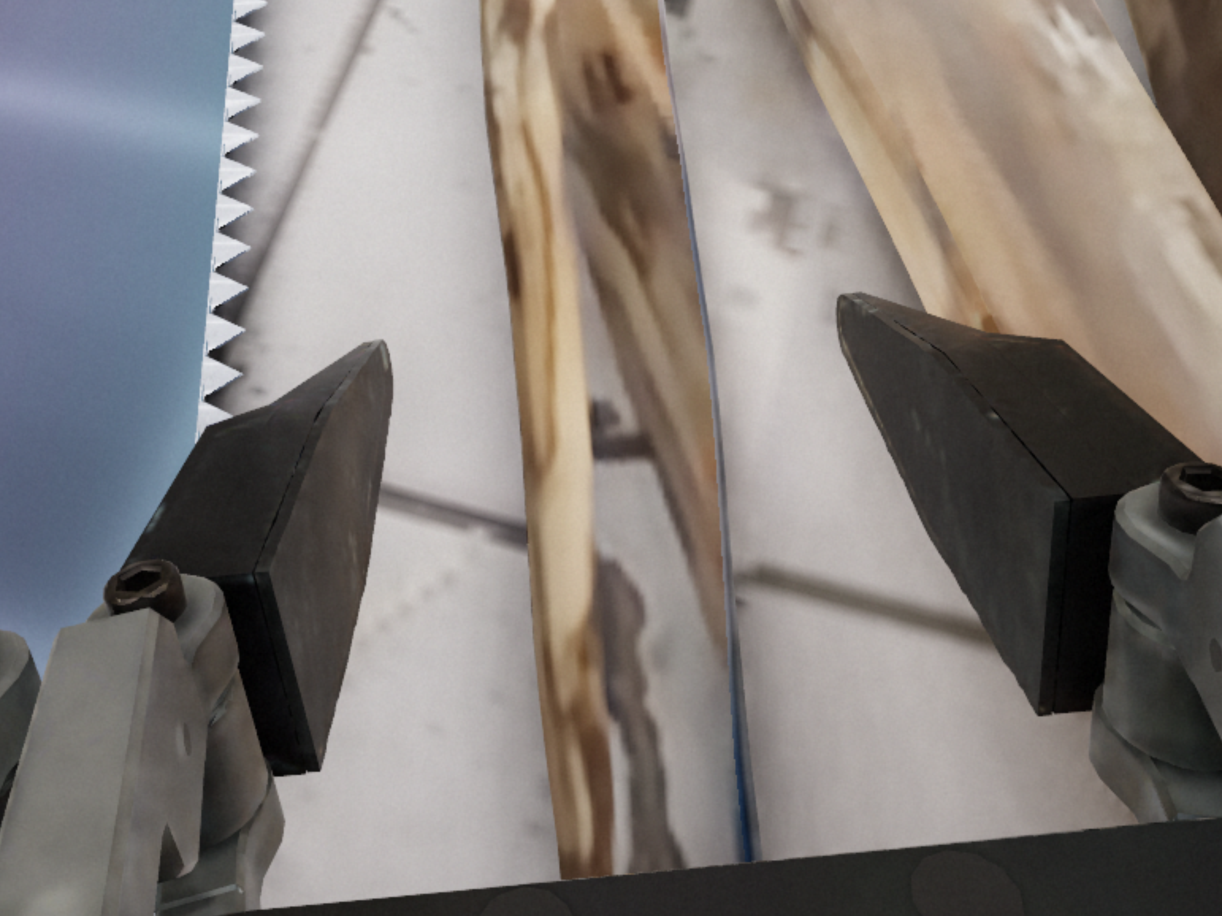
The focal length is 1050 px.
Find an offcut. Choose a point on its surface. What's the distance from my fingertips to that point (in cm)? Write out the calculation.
Where the fingertips would meet: at (610, 332), depth ≈ 13.9 cm
Offcut: at (571, 62), depth ≈ 16.1 cm
Forward = object depth - fingertip depth = 16.1 - 13.9 = 2.2 cm
Right of the fingertips ≈ -0.4 cm
Down from the fingertips ≈ -4.1 cm
Total distance = √(forward² + right² + down²) = √(2.2² + (-0.4)² + (-4.1)²) = 4.7 cm
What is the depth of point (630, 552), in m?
0.13
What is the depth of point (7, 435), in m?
0.17
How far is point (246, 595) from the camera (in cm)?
8.0
